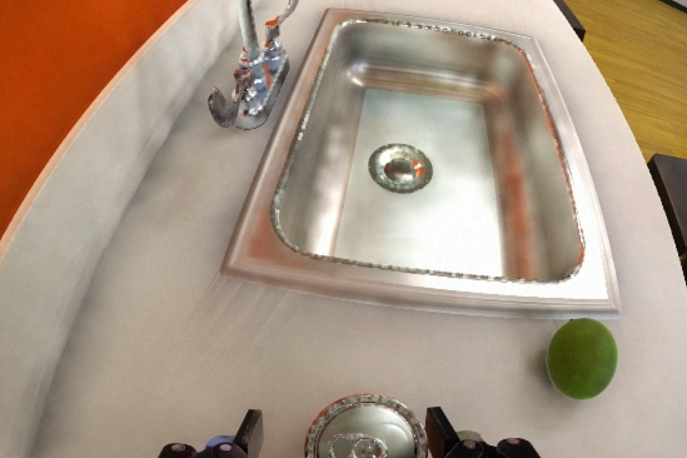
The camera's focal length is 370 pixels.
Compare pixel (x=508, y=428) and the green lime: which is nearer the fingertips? pixel (x=508, y=428)
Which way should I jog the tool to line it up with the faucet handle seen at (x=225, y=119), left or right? left
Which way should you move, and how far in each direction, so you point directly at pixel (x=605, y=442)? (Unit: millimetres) 211 to the right, 80 down
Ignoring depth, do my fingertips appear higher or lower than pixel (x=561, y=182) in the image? lower
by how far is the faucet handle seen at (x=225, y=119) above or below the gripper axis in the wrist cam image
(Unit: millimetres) 191 up
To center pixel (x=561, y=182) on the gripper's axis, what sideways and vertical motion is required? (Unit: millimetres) 252 to the right, 147 up
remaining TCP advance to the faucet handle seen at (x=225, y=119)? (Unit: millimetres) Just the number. 97
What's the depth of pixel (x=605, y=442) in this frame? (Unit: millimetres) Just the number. 183
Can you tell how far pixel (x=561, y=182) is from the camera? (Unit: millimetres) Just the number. 364
